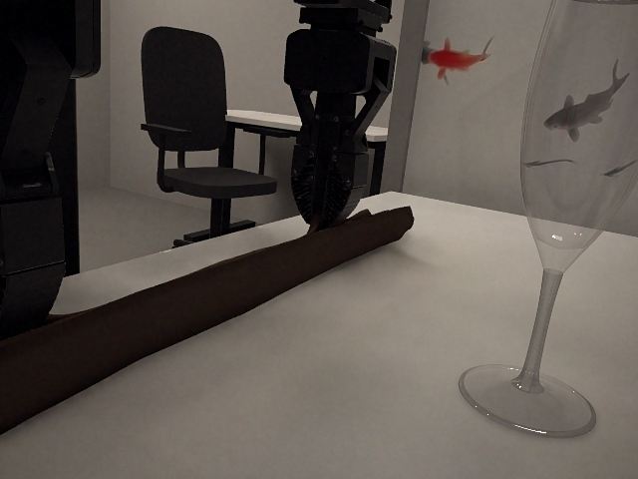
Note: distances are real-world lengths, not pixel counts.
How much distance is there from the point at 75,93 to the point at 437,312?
0.407m

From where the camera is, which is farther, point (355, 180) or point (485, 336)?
point (355, 180)

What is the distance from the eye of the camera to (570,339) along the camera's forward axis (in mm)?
396

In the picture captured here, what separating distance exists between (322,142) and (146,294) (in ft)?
0.795

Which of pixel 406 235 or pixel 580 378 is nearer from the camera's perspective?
pixel 580 378

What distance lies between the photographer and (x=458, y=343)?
370 mm

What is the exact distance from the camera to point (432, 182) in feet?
3.369

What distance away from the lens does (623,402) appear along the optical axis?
314mm

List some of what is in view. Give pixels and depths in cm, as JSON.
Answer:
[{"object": "clear wine glass", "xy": [574, 68], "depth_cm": 23.9}, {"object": "brown cloth", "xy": [47, 373], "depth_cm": 24.6}]

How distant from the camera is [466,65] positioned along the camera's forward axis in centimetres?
96.1

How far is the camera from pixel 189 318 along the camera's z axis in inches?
13.05

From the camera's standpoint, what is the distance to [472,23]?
3.099 ft

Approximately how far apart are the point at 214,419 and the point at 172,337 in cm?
7.9

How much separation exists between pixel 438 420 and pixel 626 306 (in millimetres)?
294

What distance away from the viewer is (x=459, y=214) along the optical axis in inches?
32.21

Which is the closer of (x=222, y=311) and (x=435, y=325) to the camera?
(x=222, y=311)

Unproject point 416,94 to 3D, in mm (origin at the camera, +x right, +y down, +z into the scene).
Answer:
(182, -271, 1015)

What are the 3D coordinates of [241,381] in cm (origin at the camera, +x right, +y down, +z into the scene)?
(-4.2, 7.7, 29.5)
